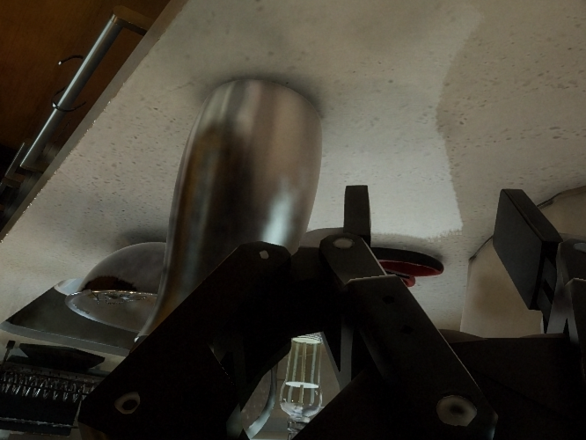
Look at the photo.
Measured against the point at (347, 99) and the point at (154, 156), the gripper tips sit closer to the point at (347, 99).
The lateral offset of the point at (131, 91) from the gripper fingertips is 17.3 centimetres to the left.
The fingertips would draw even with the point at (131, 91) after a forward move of 18.1 centimetres.
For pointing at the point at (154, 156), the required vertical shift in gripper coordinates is down.
